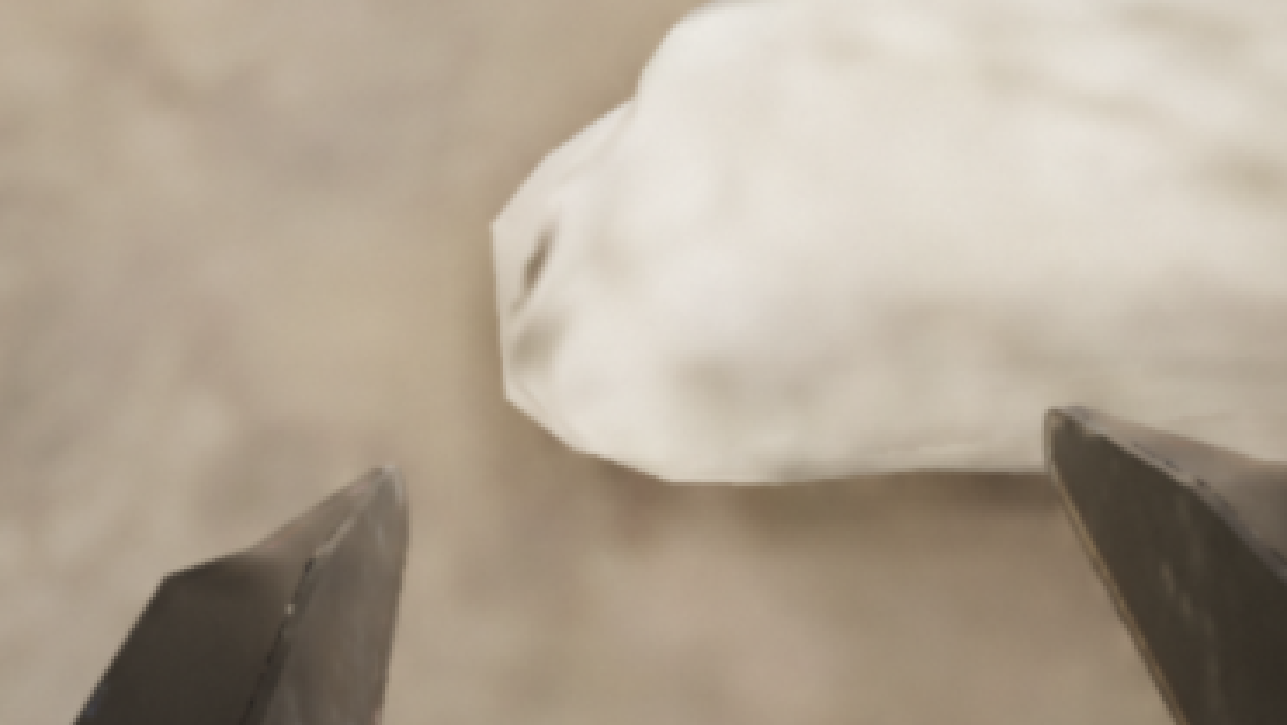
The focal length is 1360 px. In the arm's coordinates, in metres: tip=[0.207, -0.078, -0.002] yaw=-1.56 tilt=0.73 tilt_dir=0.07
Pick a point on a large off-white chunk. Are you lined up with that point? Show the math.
Large off-white chunk: at (979, 123)
Going straight down, the gripper lands at: (738, 635)
Error right in the picture ≈ 0.043 m
Error up in the picture ≈ 0.061 m
Picture right, in the arm's axes = (cos(yaw), sin(yaw)) = (cos(-1.56), sin(-1.56)) = (0.011, -1.000)
Picture up, in the arm's axes = (-sin(yaw), cos(yaw)) = (1.000, 0.011)
Move = error right · picture right + error up · picture up = 0.043 · (0.011, -1.000) + 0.061 · (1.000, 0.011) = (0.061, -0.042) m
New position = tip + move = (0.207, -0.078) + (0.061, -0.042) = (0.268, -0.120) m
Distance to move = √(0.061² + (-0.042)²) = 0.074 m
Lined up (within 0.02 m)? 0.074 ≥ 0.02, so no
